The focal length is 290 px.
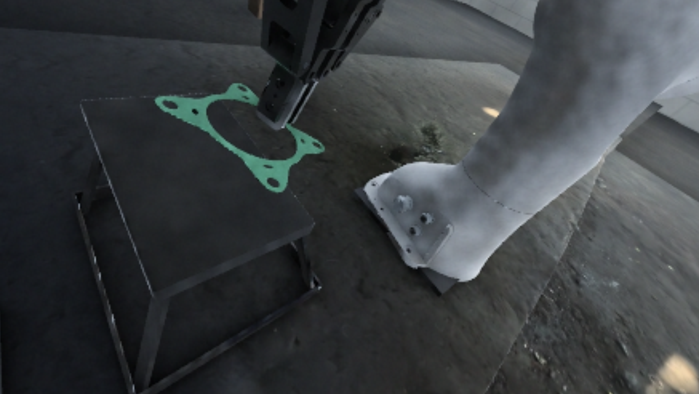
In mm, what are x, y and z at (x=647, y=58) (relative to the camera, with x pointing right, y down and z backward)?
(197, -93, -202)

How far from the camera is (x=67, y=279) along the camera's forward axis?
0.846 feet

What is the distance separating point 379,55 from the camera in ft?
3.558

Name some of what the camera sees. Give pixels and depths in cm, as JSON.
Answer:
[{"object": "dark low stool", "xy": [207, 191], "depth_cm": 21.4}, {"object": "green gasket", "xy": [258, 168], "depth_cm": 14.4}]

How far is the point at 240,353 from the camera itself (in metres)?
0.275

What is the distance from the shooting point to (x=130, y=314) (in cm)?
26.0

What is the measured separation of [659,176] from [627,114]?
173.8 centimetres

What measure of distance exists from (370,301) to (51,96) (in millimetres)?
546

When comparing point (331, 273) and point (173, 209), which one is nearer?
point (173, 209)

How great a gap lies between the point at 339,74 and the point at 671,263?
1.074 metres

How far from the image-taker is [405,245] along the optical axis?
1.430ft

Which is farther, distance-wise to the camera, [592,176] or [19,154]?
[592,176]

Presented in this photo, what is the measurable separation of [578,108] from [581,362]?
1.523 ft

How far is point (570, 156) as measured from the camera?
293 millimetres

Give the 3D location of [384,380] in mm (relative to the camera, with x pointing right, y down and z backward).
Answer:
(35, 192, -311)

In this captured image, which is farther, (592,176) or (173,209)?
(592,176)

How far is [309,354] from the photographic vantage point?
0.979 ft

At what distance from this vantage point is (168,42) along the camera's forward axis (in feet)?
1.995
